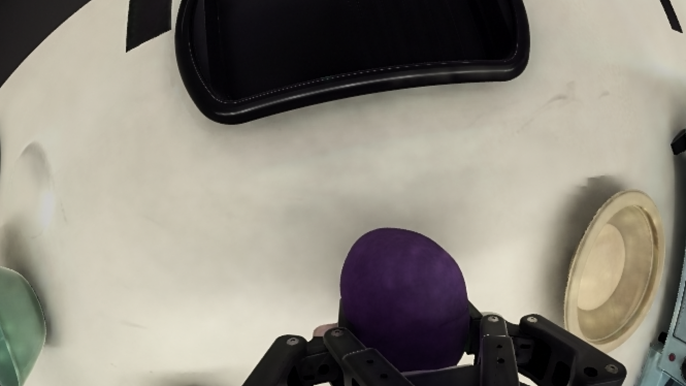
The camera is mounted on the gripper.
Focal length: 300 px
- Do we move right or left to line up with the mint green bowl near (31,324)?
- left
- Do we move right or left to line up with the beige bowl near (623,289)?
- right
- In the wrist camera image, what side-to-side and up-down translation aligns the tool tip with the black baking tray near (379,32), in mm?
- 7 mm left / 182 mm up
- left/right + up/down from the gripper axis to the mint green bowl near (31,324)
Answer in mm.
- 379 mm left / 53 mm down
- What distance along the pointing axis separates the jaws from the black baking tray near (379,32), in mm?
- 49 mm
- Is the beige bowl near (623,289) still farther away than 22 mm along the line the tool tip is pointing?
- yes
